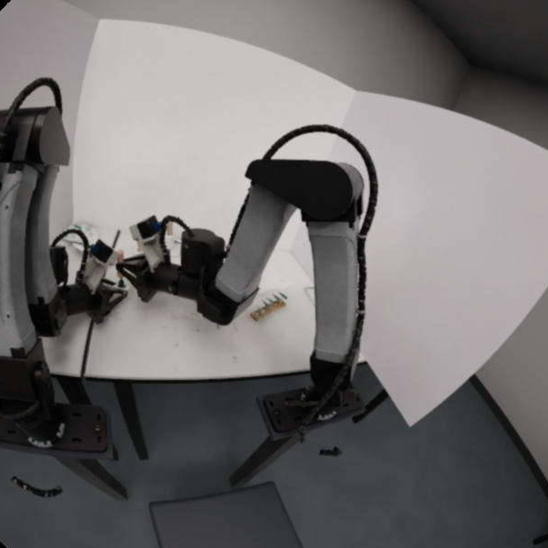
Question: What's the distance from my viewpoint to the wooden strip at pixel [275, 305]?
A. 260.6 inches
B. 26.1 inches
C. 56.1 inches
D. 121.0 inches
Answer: B

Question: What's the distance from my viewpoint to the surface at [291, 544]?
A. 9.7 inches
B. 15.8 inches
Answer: B

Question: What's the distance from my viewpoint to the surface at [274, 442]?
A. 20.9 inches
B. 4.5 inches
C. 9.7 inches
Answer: A

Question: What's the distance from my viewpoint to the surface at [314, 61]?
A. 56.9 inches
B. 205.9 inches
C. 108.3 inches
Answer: A

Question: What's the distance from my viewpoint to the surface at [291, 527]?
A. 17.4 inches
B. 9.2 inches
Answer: A

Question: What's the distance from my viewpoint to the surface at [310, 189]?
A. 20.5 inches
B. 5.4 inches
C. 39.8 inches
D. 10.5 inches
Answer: D

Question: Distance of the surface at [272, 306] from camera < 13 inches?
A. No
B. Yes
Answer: A

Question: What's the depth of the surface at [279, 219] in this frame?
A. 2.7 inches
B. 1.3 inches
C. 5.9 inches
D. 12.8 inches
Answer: D

